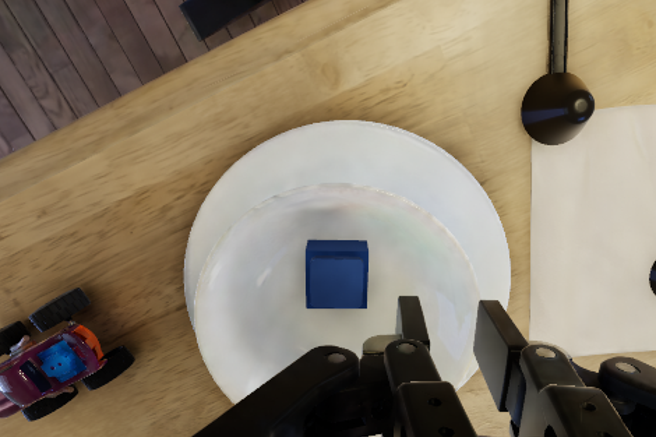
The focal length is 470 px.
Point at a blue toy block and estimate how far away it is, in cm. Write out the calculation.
Location: (342, 267)
Edge pixels: (337, 240), (337, 308)
Size in the image = 308 - 240 = 68 px
Physical size ≈ 3.6 cm
Distance = focal length · physical size / size in the image = 470 · 3.6 / 68 = 24.9 cm
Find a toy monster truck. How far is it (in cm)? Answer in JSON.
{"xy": [35, 366], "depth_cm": 23.2}
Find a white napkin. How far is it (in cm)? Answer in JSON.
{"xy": [612, 175], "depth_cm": 25.7}
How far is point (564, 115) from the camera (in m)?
0.22
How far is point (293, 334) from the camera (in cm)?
27.2
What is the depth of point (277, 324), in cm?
26.8
